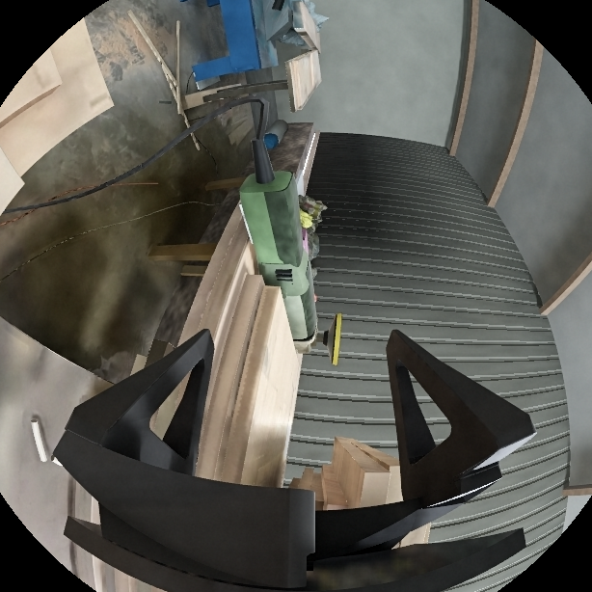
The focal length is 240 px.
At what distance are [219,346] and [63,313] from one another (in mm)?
1001

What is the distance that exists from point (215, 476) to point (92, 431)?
5.91 inches

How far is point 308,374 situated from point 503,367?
1326mm

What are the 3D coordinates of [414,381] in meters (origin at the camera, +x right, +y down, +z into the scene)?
(0.675, 0.486, 1.223)

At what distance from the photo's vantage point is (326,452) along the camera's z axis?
41.60 inches

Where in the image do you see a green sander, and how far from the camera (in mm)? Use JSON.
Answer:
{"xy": [261, 200], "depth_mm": 195}

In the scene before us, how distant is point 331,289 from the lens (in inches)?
64.05

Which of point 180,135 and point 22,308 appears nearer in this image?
point 180,135

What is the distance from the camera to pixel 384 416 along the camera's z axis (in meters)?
1.133

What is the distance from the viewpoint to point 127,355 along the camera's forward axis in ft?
3.512

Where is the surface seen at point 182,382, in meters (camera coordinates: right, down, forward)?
(-0.089, 0.067, 0.169)

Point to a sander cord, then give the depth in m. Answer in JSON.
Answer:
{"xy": [235, 103], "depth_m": 0.140}

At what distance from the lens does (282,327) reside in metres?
0.283

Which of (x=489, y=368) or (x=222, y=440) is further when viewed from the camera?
(x=489, y=368)

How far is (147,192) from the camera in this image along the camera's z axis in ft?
3.630

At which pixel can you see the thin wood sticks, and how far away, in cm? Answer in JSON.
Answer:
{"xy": [169, 75], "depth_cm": 90.2}

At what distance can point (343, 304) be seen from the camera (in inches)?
61.19

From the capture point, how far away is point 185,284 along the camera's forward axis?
1.516 m

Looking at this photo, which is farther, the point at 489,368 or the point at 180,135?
the point at 489,368

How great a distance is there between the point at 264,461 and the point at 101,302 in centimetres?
111.3
